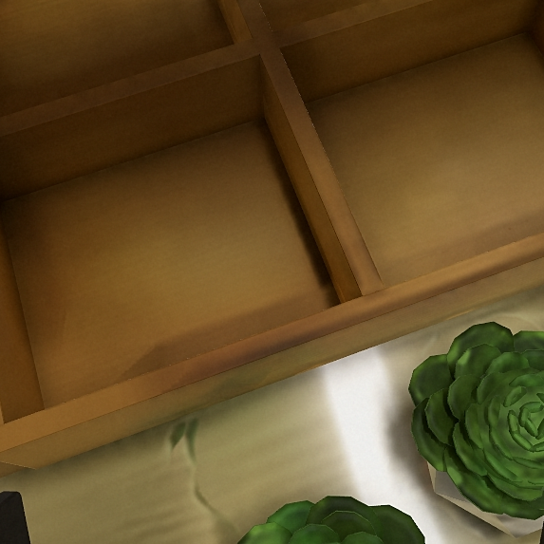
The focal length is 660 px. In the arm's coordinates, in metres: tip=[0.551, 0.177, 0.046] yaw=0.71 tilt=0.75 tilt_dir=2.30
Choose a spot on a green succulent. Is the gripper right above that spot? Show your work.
Green succulent: at (472, 435)
Where the gripper would land: (290, 522)
Offset right in the picture ≈ 0.056 m
Offset up in the picture ≈ 0.025 m
Picture right, in the arm's axes = (cos(yaw), sin(yaw)) = (cos(0.71), sin(0.71)) = (0.758, 0.652)
Picture up, in the arm's axes = (-sin(yaw), cos(yaw)) = (-0.652, 0.758)
Move = offset right · picture right + offset up · picture up = 0.056 · (0.758, 0.652) + 0.025 · (-0.652, 0.758) = (0.026, 0.055) m
New position = tip + move = (0.551, 0.177) + (0.026, 0.055) = (0.577, 0.232) m
Length of the move = √(0.026² + 0.055²) = 0.061 m
Lined up (within 0.02 m)? 0.061 ≥ 0.02, so no
